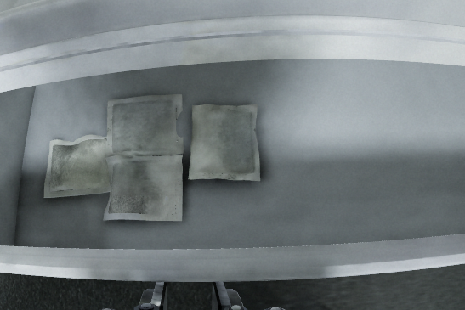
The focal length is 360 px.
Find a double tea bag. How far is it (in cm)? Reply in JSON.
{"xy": [136, 145], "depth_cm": 33.6}
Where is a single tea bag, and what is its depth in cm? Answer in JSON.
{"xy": [228, 151], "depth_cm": 31.6}
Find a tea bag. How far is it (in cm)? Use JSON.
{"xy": [68, 162], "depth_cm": 34.2}
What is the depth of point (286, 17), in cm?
20.5
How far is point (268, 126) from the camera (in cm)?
32.7
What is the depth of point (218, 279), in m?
0.175
